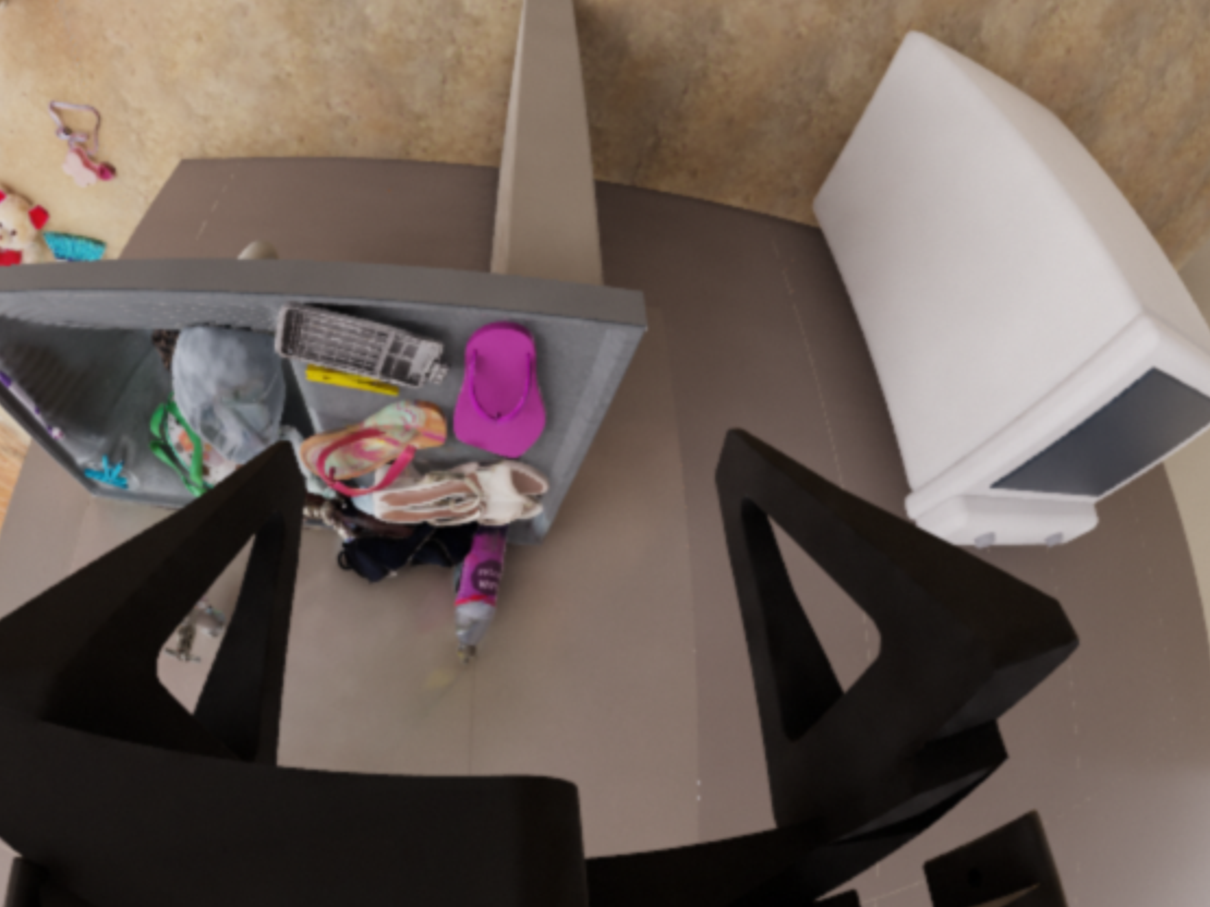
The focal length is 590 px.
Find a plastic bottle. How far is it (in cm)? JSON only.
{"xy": [480, 589], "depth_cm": 86.2}
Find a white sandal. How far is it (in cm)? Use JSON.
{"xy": [408, 489], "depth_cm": 74.2}
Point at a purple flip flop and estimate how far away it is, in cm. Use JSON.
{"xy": [506, 382], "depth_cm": 58.0}
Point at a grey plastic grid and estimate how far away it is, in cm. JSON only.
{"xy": [367, 343], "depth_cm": 52.5}
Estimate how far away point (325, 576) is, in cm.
91.1
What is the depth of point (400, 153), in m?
1.419
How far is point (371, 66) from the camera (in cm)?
118.0
